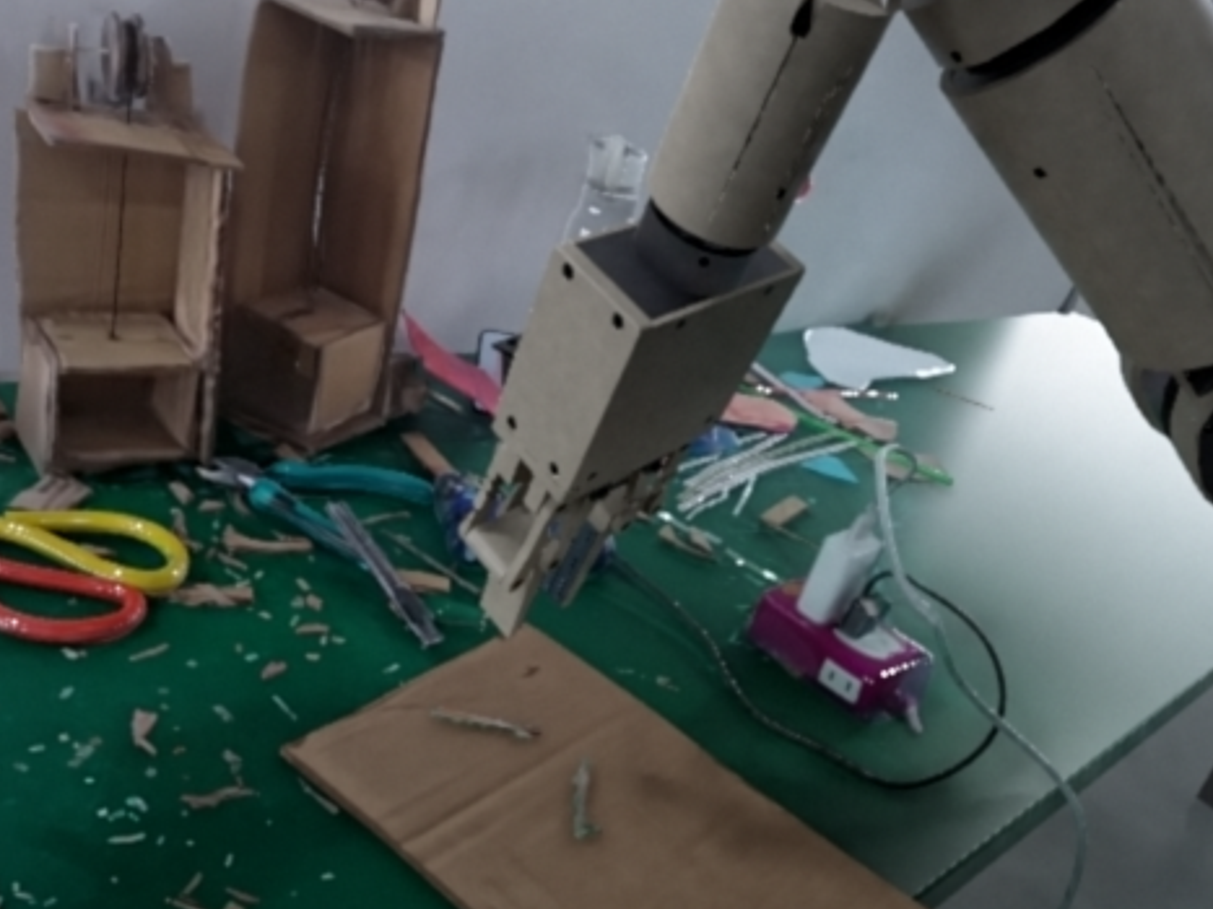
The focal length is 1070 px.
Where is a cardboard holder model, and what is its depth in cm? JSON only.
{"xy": [92, 193], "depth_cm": 66.5}
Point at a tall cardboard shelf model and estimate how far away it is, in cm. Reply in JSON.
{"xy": [305, 58], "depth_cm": 70.5}
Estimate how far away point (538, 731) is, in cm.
55.8
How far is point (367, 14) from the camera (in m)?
0.675
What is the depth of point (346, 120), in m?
0.750
